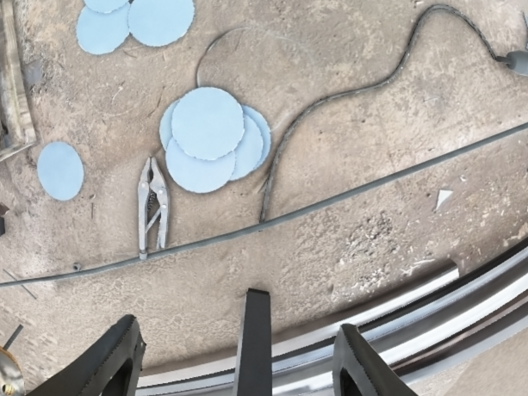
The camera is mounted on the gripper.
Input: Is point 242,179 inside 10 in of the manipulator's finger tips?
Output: no
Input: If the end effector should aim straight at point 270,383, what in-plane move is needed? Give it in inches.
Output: right 1.4 in and down 11.5 in
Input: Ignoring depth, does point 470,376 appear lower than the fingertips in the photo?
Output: yes
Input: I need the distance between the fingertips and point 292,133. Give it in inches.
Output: ~16.7 in
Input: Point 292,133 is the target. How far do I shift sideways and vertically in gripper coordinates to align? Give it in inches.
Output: right 2.7 in and down 2.4 in
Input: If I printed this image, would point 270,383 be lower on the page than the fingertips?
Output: yes
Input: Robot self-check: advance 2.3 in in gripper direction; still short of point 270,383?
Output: yes
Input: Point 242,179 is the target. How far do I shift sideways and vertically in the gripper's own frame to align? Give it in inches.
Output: left 0.4 in and down 5.4 in
